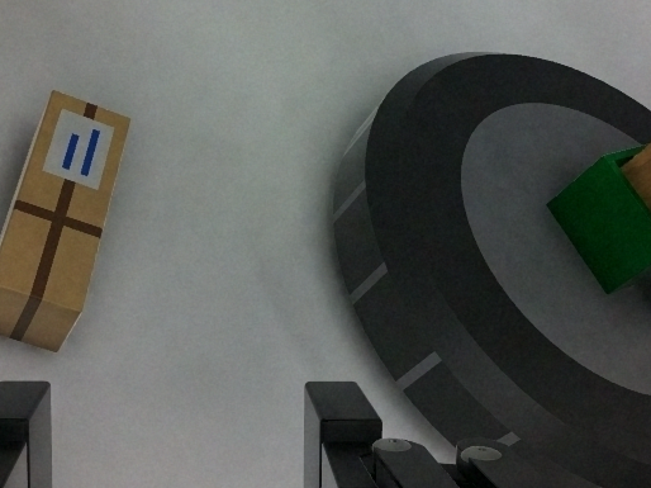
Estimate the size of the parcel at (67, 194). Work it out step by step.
True span ≈ 6.7 cm
Edge pixels: (19, 340), (97, 105)
Span in the image = √((97 − 19)² + (340 − 105)²) = 248 px
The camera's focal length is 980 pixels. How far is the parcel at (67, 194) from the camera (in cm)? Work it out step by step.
Depth = focal length × true span ÷ span in the image = 980 × 6.7 ÷ 248 = 26.5 cm
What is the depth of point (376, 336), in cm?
27.5
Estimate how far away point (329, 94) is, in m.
0.341
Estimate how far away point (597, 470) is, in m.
0.253
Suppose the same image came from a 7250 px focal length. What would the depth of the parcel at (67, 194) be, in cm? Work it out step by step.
Depth = focal length × true span ÷ span in the image = 7250 × 6.7 ÷ 248 = 195.9 cm
